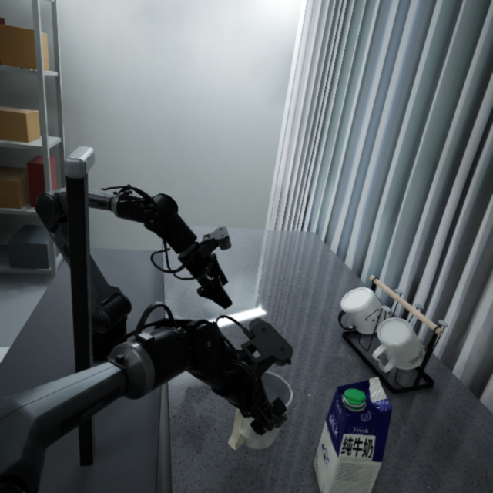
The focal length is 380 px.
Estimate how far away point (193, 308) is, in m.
1.082
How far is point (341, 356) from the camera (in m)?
0.969
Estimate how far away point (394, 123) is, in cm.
128.3
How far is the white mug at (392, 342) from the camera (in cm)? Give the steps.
Real size ≈ 12.1 cm
Edges: (381, 322), (408, 369)
Size in the image = √((408 - 381)² + (369 - 322)²) = 54 px
Distance from the camera = focal length · real size / size in the image = 380 · 12.1 / 54 = 85.1 cm
